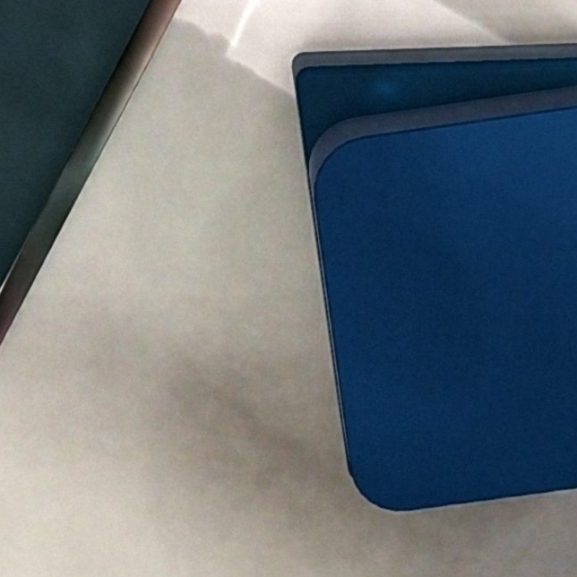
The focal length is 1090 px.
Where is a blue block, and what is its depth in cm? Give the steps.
Position in the image: (491, 262)
Opposite edges: (499, 45), (559, 490)
Span in the image = √((559 - 499)² + (490 - 45)²) = 449 px
Real span ≈ 7.5 cm
Distance from the camera = focal length × real span / span in the image = 1090 × 7.5 / 449 = 18.2 cm
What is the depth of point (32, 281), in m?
0.23
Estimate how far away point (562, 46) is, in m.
0.21
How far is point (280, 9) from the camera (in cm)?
21.3
